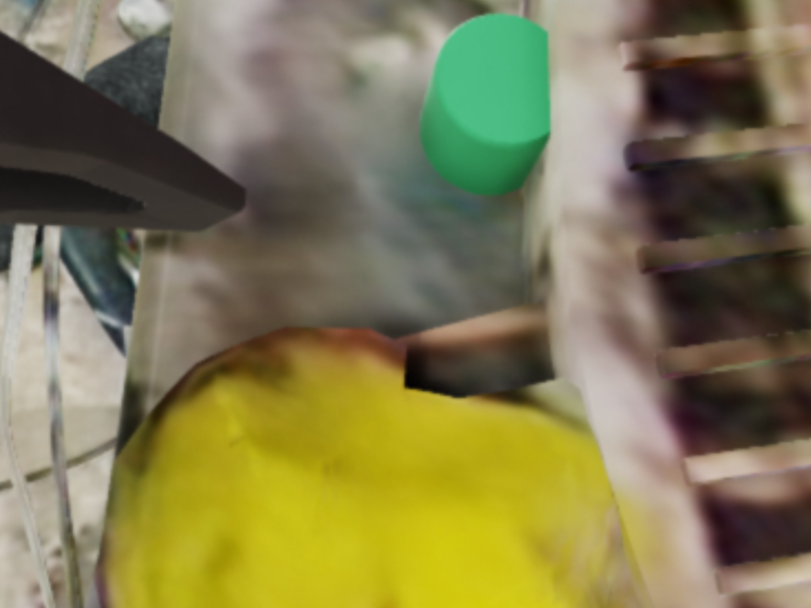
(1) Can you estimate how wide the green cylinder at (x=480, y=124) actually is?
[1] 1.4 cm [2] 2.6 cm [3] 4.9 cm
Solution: 2
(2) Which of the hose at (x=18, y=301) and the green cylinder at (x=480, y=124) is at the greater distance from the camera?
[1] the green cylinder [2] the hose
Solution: 2
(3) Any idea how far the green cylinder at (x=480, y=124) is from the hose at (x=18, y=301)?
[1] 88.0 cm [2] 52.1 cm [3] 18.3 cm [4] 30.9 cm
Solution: 2
